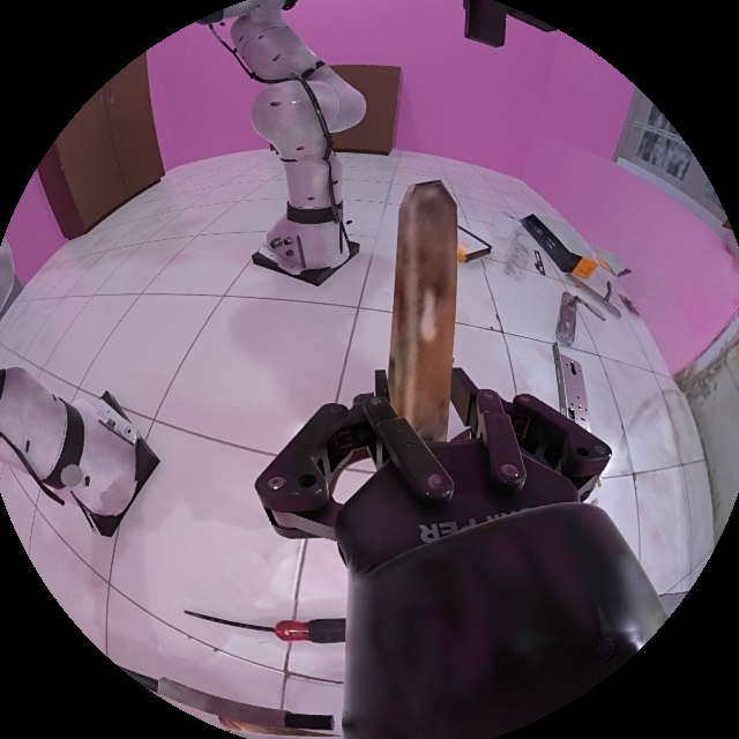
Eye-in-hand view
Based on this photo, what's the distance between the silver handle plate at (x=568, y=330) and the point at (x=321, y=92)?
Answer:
69.3 centimetres
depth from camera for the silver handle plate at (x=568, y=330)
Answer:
51.4 centimetres
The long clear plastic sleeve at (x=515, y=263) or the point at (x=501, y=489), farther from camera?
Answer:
The long clear plastic sleeve at (x=515, y=263)
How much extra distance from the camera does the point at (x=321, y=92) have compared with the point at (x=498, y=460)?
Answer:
17.1 centimetres
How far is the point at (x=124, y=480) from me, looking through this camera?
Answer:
23.9 centimetres
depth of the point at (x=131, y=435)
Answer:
29.0 centimetres
